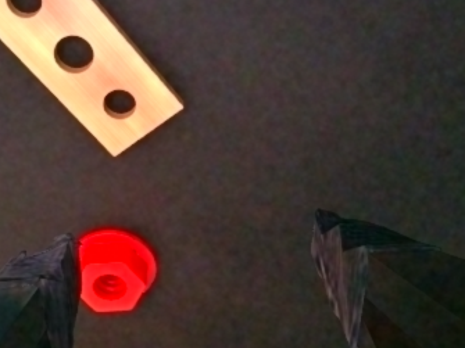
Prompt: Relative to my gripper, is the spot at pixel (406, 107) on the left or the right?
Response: right

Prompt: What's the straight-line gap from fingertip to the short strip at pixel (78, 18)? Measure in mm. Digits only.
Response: 83

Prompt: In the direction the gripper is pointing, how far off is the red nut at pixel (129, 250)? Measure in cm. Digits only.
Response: 7.3

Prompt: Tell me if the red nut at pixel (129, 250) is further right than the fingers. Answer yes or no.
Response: No.

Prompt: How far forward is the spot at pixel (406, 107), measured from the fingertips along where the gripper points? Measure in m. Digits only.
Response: 0.073

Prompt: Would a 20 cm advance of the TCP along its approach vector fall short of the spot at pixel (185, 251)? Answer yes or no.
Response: No.

